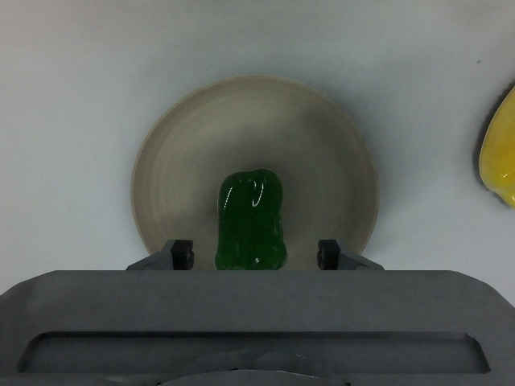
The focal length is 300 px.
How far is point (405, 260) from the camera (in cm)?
32.1
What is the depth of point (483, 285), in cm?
12.3
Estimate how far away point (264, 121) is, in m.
0.269
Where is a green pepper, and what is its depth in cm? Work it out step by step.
Pixel: (255, 234)
Opposite edges: (218, 218), (281, 218)
Apparent span = 281 − 218 = 63 px
Real span ≈ 5.3 cm
Depth = focal length × real span ÷ apparent span = 300 × 5.3 ÷ 63 = 25.2 cm
